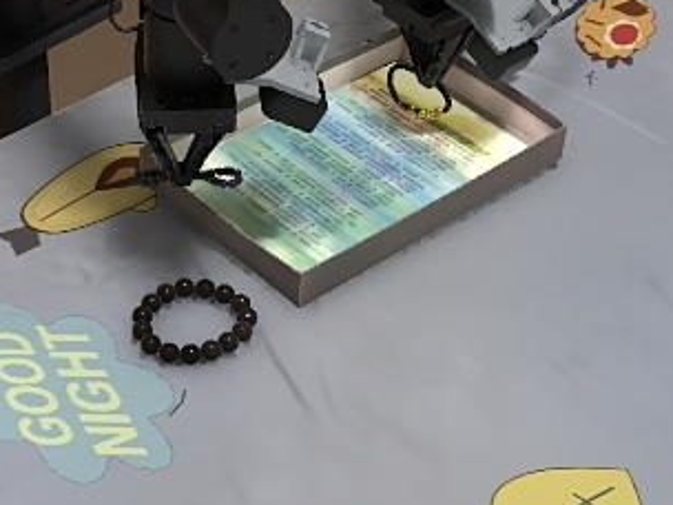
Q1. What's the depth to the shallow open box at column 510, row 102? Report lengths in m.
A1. 1.291 meters

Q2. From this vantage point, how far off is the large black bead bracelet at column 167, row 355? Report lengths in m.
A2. 1.036 meters

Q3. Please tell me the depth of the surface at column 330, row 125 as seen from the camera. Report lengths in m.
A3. 1.277 meters

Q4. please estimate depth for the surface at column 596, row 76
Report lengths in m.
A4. 1.377 meters

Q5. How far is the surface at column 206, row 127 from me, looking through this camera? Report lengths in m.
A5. 1.011 meters

